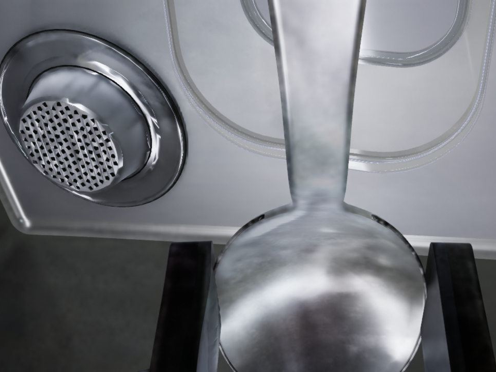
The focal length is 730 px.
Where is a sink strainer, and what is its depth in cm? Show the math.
Position in the image: (45, 78)
Edges: (8, 50), (174, 185)
Size in pixels = sqrt((174 - 8)^2 + (185 - 50)^2) = 214 px
Real size ≈ 11.4 cm
Distance from the camera = focal length * real size / size in pixels = 730 * 11.4 / 214 = 38.9 cm
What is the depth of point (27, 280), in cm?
43.0
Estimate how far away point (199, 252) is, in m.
0.12
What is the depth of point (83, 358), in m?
0.37
